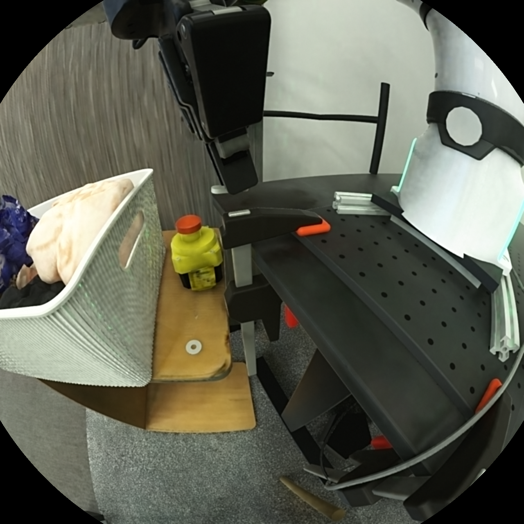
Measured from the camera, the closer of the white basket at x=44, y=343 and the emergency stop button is the white basket.
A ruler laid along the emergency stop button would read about 4.1 in.
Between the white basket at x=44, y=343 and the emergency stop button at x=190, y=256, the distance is 7.8 in.
